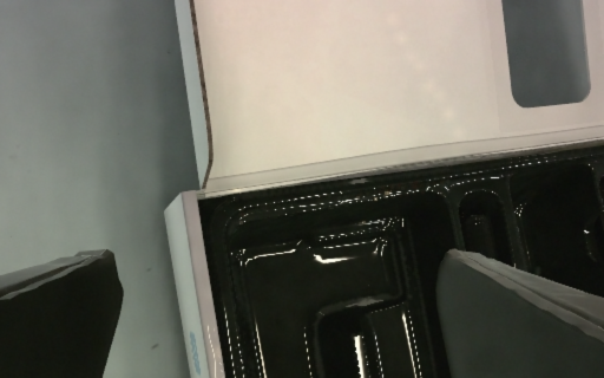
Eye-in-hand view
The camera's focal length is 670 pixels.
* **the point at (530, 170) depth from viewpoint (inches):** 12.2
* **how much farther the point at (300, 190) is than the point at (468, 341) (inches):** 6.6
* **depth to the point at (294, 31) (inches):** 10.3
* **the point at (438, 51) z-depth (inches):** 11.2
